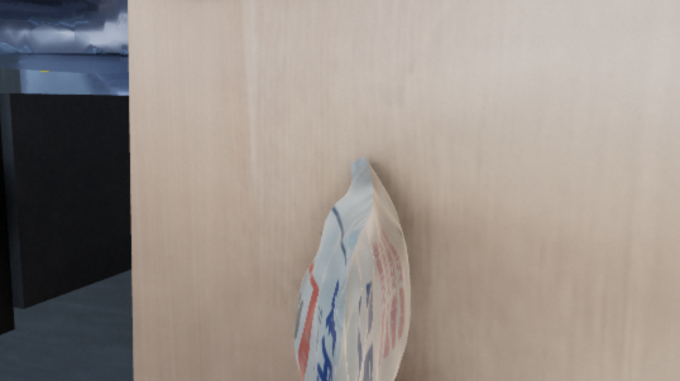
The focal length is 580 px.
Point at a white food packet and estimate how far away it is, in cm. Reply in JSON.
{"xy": [360, 236], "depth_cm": 16.9}
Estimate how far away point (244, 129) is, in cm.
30.1
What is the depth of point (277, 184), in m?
0.30
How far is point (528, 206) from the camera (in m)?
0.25
